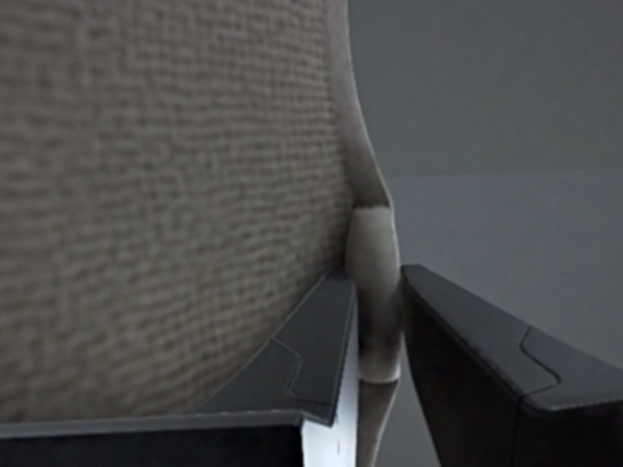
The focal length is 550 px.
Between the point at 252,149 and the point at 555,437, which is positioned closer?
the point at 555,437

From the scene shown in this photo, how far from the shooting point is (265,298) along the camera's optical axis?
0.302 ft

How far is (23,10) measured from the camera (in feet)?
0.20

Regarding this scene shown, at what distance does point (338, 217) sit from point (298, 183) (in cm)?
1.3

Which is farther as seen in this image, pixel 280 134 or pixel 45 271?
pixel 280 134

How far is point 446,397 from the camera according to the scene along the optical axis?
0.08 meters

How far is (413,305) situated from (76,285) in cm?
5.2

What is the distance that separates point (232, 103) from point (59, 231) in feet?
0.11

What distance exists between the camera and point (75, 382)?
0.216 ft

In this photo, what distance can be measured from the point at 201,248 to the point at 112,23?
0.106 ft

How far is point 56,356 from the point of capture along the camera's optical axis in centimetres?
6.4

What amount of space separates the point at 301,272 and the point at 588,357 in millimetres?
50

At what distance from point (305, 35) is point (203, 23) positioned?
2.4 cm

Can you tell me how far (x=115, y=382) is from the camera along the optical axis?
70 mm

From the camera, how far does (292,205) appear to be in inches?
3.82

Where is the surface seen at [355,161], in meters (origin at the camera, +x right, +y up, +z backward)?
(0.009, 0.014, -0.109)

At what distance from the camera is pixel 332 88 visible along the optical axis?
4.18 inches

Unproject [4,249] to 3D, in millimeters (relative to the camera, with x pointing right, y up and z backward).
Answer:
(-33, -2, -60)

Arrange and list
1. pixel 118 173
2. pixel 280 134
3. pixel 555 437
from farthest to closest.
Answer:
1. pixel 280 134
2. pixel 118 173
3. pixel 555 437

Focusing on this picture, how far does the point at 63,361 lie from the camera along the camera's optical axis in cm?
6.5

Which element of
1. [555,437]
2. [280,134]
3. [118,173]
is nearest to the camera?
[555,437]

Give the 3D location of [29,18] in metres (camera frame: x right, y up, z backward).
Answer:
(-0.031, 0.024, -0.061)
